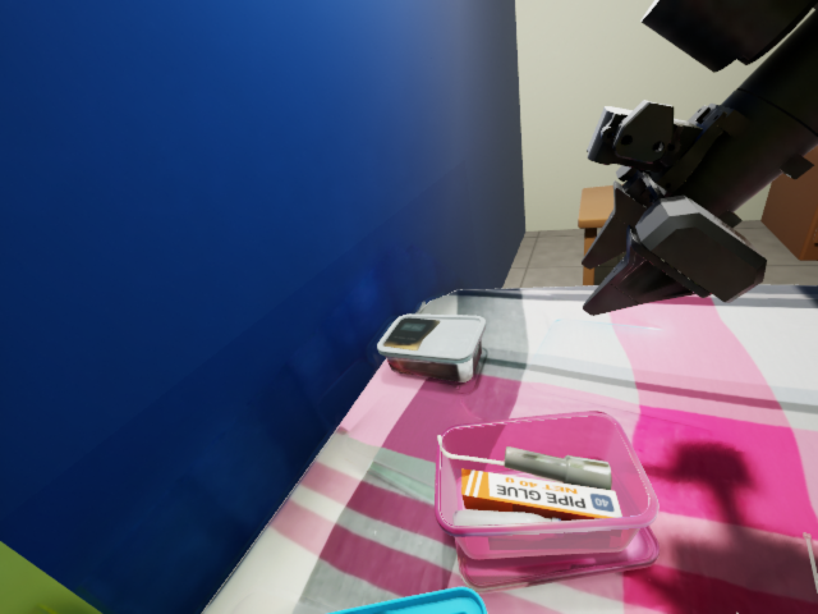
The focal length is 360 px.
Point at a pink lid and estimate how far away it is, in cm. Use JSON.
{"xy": [518, 572], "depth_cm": 33.1}
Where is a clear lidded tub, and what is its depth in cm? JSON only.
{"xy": [445, 369], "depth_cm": 55.2}
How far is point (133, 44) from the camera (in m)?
0.310
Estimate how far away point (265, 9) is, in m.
0.430
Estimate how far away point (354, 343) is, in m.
0.625
